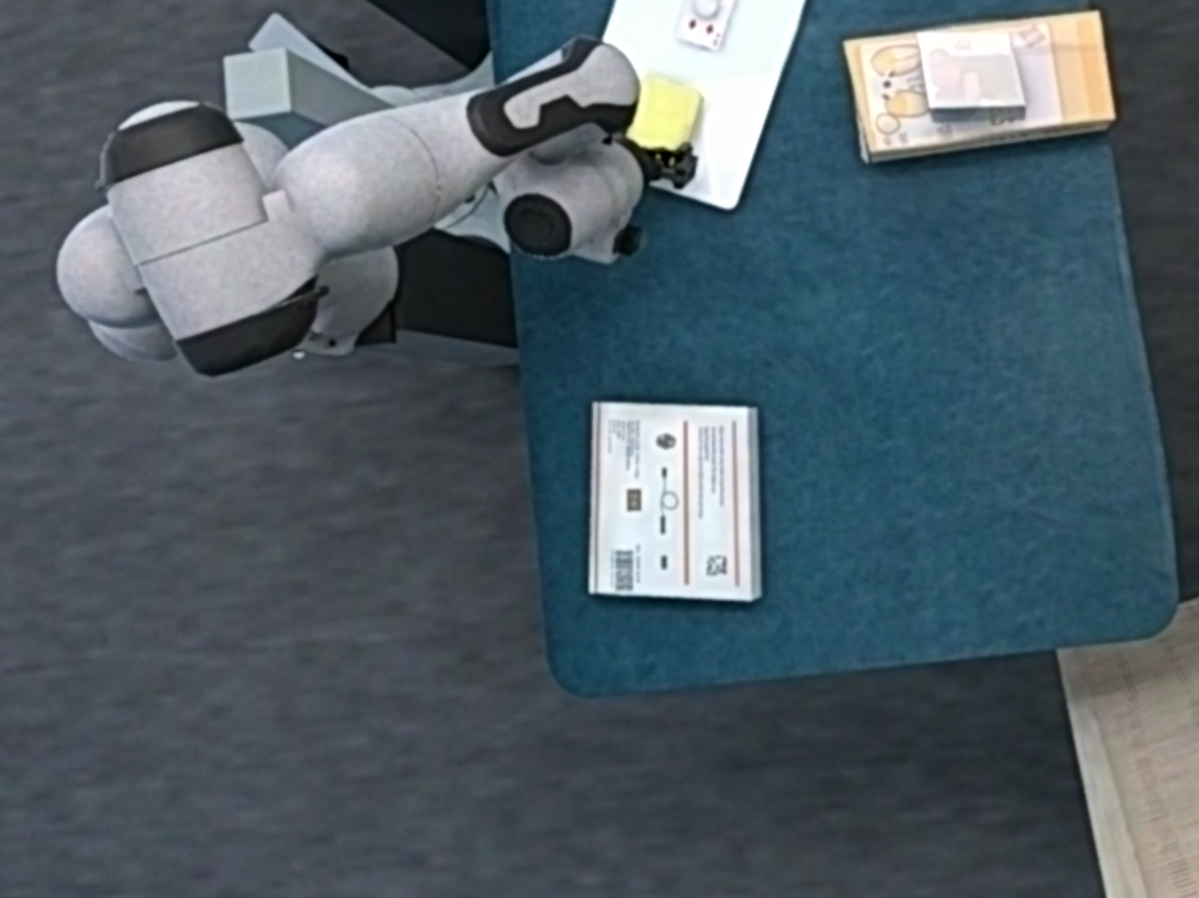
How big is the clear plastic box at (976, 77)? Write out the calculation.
Real size ~ 9.9 cm
Edge pixels: (924, 77), (1018, 77)
Apparent size = 1018 - 924 = 94 px
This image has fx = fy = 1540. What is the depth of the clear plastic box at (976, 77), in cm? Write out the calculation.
Distance = focal length * real size / apparent size = 1540 * 9.9 / 94 = 162.2 cm
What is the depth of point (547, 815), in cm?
244.6
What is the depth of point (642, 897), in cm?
241.2
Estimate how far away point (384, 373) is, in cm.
257.1
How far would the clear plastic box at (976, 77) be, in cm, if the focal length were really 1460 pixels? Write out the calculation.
Distance = focal length * real size / apparent size = 1460 * 9.9 / 94 = 153.8 cm
